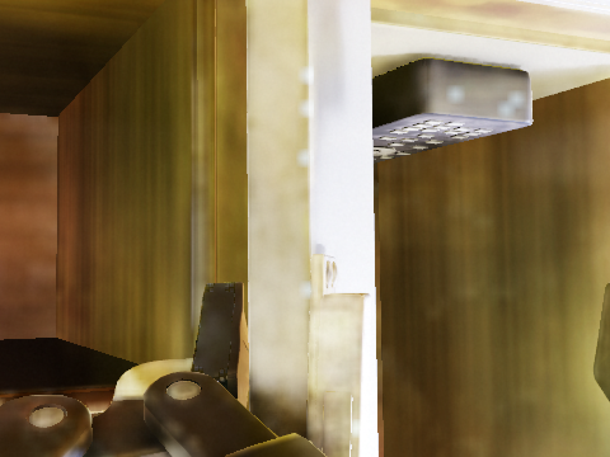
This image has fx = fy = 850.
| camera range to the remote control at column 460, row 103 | 34 centimetres |
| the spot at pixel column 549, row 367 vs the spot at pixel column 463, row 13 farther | the spot at pixel column 549, row 367 |
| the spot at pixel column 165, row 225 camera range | 28 centimetres |
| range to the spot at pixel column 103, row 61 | 36 centimetres |
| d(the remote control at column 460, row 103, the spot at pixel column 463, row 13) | 4 centimetres |
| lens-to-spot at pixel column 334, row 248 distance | 16 centimetres |
